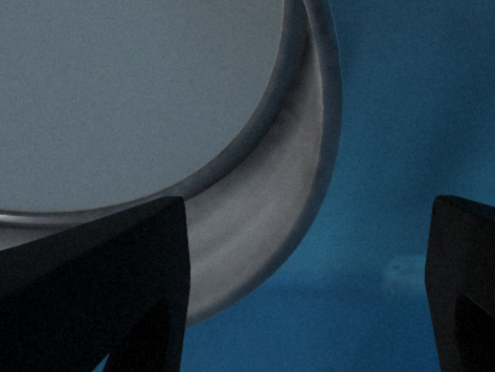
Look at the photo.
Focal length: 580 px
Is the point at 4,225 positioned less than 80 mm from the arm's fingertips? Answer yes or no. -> No
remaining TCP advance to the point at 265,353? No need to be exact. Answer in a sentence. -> In the pointing direction, the distance still to close between the jaws and the point at 265,353 is 0.06 m.
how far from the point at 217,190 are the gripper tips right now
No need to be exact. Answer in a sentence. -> The gap from the gripper tips to the point at 217,190 is around 0.07 m.
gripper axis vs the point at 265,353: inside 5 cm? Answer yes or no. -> No
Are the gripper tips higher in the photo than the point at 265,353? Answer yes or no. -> Yes.
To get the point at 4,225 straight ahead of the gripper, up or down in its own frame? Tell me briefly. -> The gripper should go down.
